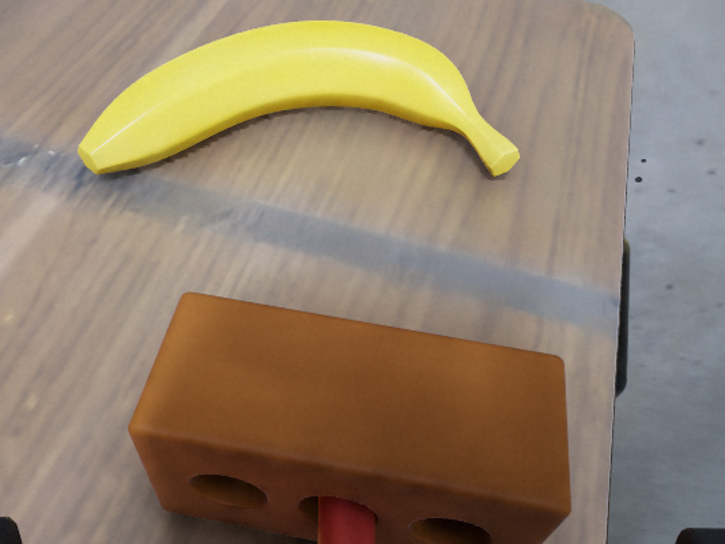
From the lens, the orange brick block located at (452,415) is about 15.5 centimeters away.
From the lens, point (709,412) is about 62.5 centimeters away.
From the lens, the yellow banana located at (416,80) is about 28.2 centimeters away.
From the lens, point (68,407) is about 20.5 centimeters away.
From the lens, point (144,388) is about 15.4 centimeters away.
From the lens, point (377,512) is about 16.1 centimeters away.
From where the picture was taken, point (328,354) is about 16.3 centimeters away.
